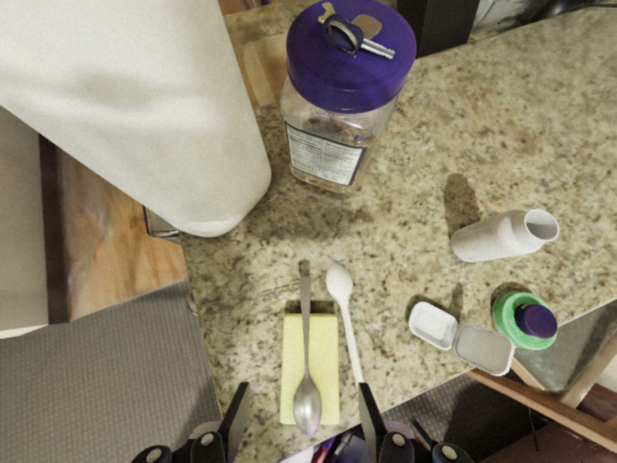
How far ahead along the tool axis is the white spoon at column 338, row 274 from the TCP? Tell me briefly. About 14.3 cm.
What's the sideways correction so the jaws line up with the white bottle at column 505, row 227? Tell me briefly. Roughly 21.6 cm right.
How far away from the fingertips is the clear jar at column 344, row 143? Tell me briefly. roughly 21.7 cm
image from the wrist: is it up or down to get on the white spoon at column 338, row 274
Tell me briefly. Up, as the camera sees it.
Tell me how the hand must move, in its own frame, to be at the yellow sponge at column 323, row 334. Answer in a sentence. You'd move 2.1 cm right, 1.2 cm down and 11.8 cm forward.
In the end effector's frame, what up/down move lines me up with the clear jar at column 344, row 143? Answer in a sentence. Go 20.4 cm up.
